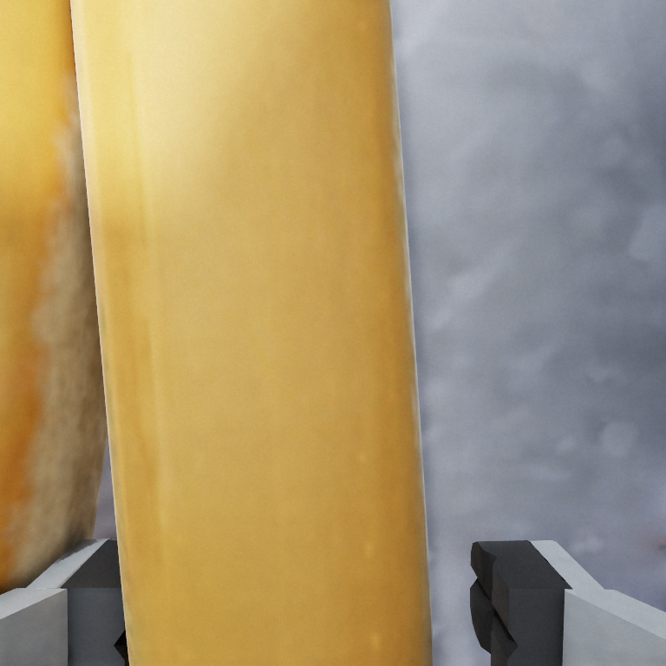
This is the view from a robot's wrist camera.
Please report the distance between the lens and the spot at pixel column 161, row 0. In inches, please.
=> 2.0
Find the depth of the spot at pixel column 61, row 417. In inches, please.
=> 2.7
From the camera, how far is the spot at pixel column 97, row 659? In inches, please.
=> 2.6
Let me know the depth of the spot at pixel column 3, row 316. In inches, please.
=> 2.3
